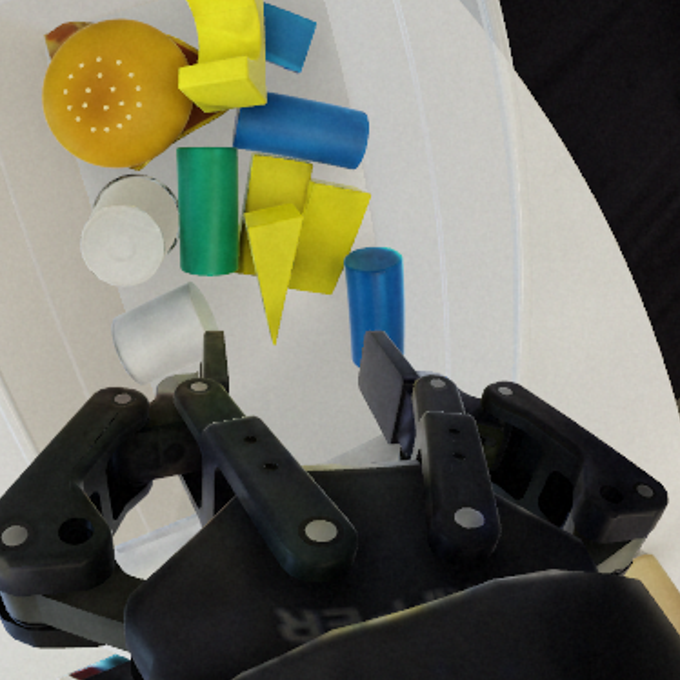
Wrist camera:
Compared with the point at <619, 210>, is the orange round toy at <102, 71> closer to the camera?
Yes
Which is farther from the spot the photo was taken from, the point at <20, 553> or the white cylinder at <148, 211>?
The white cylinder at <148, 211>
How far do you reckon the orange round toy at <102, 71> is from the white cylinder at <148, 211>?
2.6 inches
